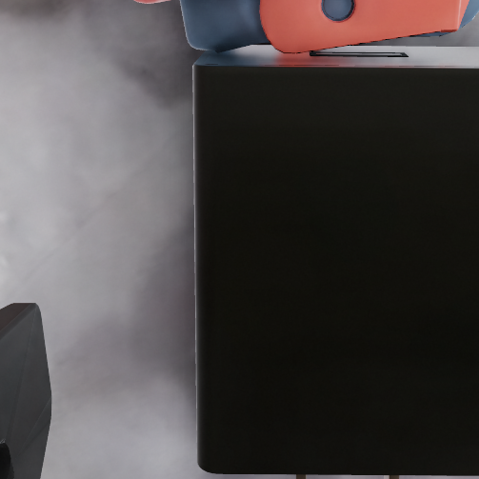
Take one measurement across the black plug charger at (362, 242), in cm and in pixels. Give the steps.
Real size ~ 5.4 cm
Edges: (361, 474), (364, 45)
Size in pixels = sqrt((364 - 361)**2 + (474 - 45)**2) = 429 px
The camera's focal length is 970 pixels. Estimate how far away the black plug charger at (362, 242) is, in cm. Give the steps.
Distance from the camera = focal length * real size / size in pixels = 970 * 5.4 / 429 = 12.2 cm
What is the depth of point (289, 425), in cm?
12.0
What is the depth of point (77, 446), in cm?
15.3
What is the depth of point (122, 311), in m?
0.15
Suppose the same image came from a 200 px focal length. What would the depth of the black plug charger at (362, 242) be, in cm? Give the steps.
Distance from the camera = focal length * real size / size in pixels = 200 * 5.4 / 429 = 2.5 cm
